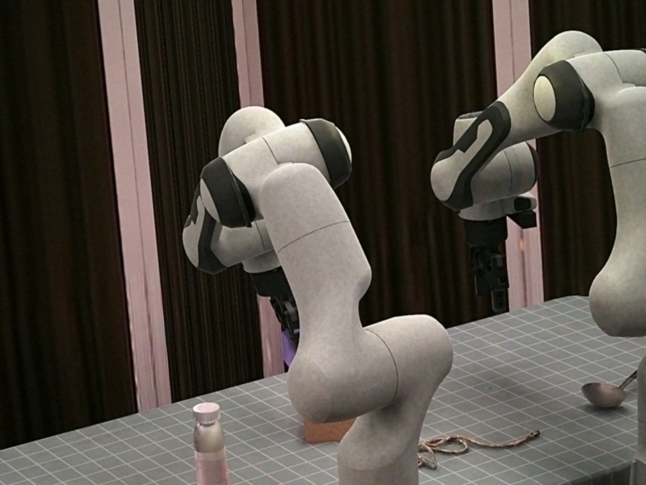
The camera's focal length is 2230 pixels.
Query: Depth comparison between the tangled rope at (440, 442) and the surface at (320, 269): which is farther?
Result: tangled rope at (440, 442)
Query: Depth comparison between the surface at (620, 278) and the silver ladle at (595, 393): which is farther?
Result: silver ladle at (595, 393)
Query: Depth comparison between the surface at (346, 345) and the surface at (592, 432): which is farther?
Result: surface at (592, 432)
